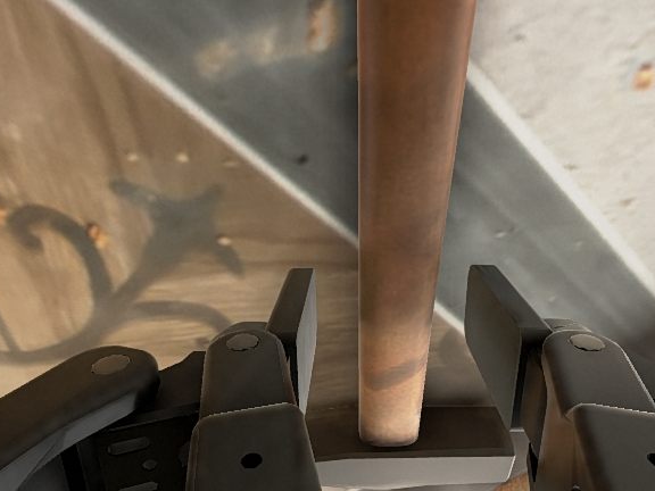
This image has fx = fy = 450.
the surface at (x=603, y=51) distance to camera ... 96 millimetres
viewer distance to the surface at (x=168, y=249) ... 130 millimetres
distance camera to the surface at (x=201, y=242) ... 128 millimetres
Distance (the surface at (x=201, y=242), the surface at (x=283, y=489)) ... 97 millimetres
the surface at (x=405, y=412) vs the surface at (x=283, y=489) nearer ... the surface at (x=283, y=489)
